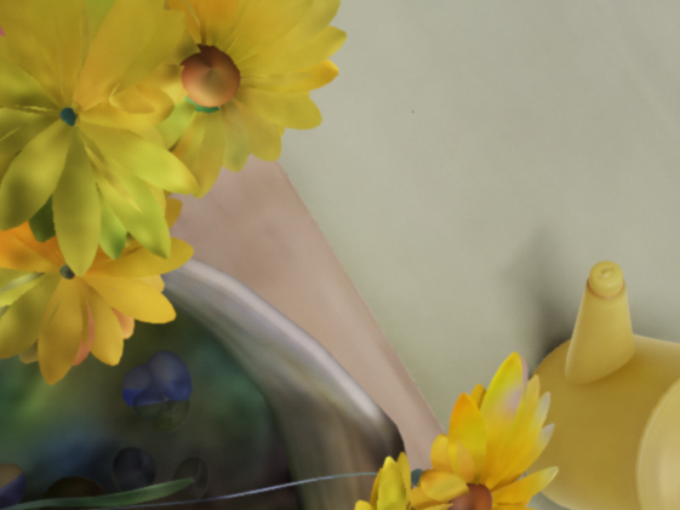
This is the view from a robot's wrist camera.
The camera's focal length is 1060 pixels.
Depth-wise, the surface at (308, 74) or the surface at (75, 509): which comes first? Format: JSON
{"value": "surface at (308, 74)"}
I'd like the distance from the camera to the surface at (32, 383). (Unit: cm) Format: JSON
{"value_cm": 24.0}
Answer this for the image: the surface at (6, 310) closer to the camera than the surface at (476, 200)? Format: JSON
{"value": true}
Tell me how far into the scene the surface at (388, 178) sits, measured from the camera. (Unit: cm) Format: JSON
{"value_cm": 52.3}
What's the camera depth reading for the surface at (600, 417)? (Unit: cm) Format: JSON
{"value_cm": 47.3}
